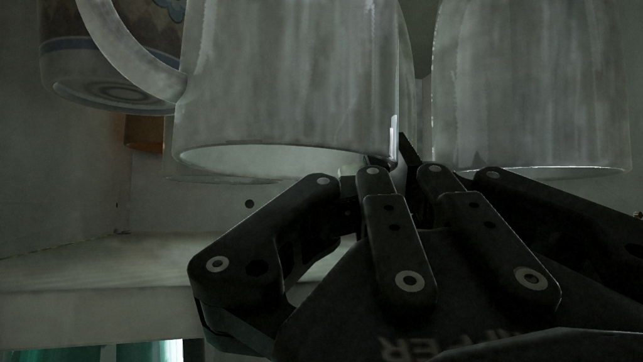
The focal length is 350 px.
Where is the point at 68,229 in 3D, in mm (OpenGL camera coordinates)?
(-169, -33, -237)

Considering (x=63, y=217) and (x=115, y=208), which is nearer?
(x=63, y=217)

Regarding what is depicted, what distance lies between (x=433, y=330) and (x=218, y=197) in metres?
0.35

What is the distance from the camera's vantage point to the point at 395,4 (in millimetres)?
146

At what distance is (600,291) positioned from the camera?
0.08 meters

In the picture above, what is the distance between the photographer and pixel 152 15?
163 mm

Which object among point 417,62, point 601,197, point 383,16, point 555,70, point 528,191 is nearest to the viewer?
point 528,191

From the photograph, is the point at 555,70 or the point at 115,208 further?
the point at 115,208

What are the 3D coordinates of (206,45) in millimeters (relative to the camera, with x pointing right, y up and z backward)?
(-39, 46, -121)

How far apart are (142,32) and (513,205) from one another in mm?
170

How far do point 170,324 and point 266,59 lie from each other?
0.306ft

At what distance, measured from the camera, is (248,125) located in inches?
4.35

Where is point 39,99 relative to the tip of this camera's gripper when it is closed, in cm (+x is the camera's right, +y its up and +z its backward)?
(-18.6, 3.1, -2.7)

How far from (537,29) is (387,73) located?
3.35 inches

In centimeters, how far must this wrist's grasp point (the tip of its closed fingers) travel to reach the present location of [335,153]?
3.2

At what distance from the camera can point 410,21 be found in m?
0.32

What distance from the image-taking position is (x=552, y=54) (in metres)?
0.16

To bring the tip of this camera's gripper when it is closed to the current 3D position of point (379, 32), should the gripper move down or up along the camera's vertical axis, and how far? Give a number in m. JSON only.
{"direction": "up", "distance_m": 0.040}

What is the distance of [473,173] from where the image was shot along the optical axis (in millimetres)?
243

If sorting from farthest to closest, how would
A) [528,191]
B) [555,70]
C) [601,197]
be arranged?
[601,197] > [555,70] > [528,191]

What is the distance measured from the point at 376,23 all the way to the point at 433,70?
9.4cm

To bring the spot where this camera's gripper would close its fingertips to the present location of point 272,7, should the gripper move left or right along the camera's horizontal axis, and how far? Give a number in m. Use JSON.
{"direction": "left", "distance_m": 0.044}

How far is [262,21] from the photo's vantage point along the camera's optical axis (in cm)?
11.4

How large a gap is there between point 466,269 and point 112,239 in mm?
271

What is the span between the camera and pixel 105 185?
0.30m

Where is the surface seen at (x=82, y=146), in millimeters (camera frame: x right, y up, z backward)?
(-171, 25, -254)

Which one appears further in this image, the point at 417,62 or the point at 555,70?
the point at 417,62
